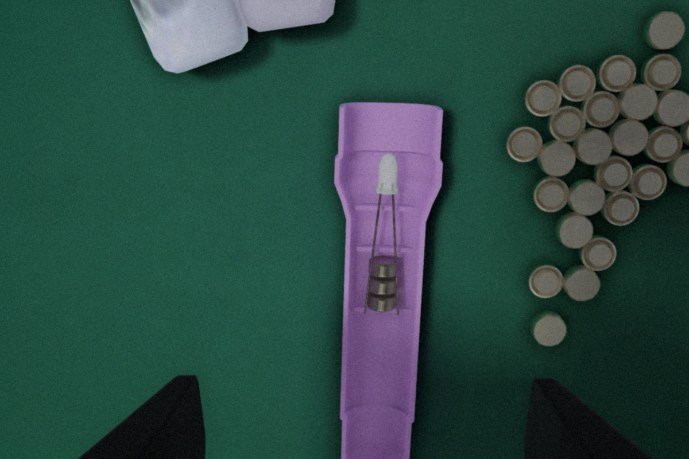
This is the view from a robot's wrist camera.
**Distance of point <511, 403> from the lens? Give it in inches. Number only.**
7.6

**In the approach direction, what's the distance between the fingertips and the purple shell? Give it in inches. Number only.**
2.7

**what sideways move puts the gripper in line with the purple shell? Give it in inches. Number only. Use signs: + is right.**
0.2

**What is the fingertip distance to point <354, 393>? Give it in inches. Number only.**
2.9

**How much approach distance remains between the fingertips and the short cylinder at <657, 32>? Give it in inches. Number only.**
3.1

**wrist camera vertical offset from the gripper's centerline to the short cylinder at <657, 32>
Give it in inches. Number only. Positive means up.**
1.3

